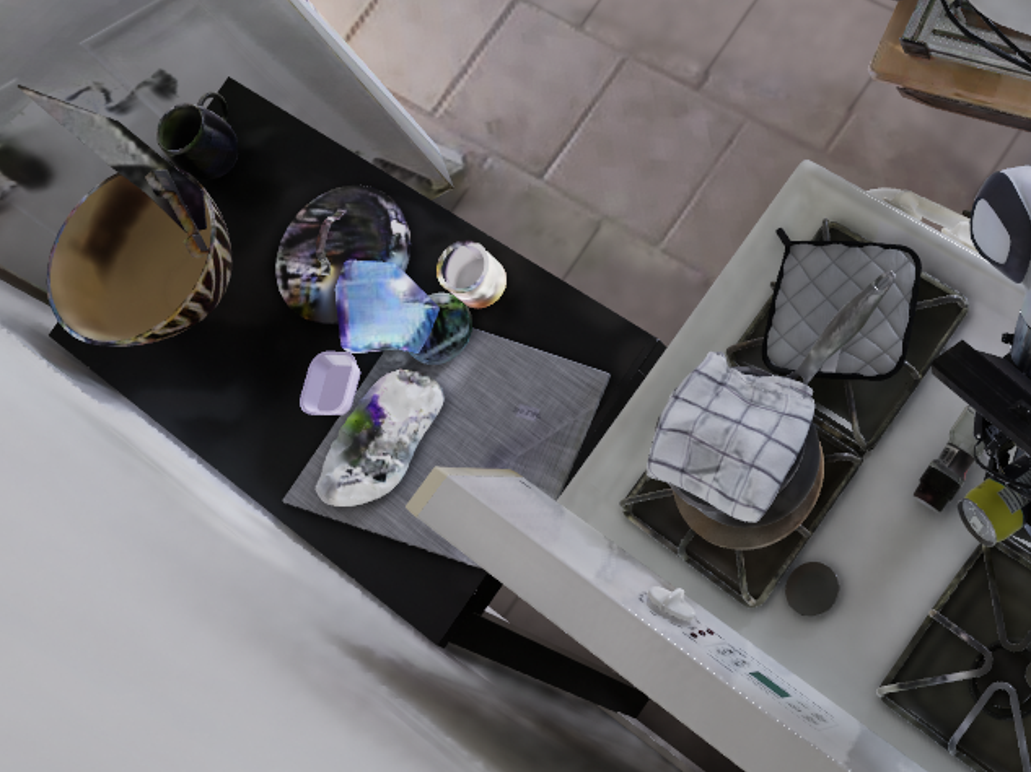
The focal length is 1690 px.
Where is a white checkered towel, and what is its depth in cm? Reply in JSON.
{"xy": [763, 430], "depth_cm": 181.7}
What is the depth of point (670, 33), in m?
3.333
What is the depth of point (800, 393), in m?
1.848
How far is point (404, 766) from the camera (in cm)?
148.5
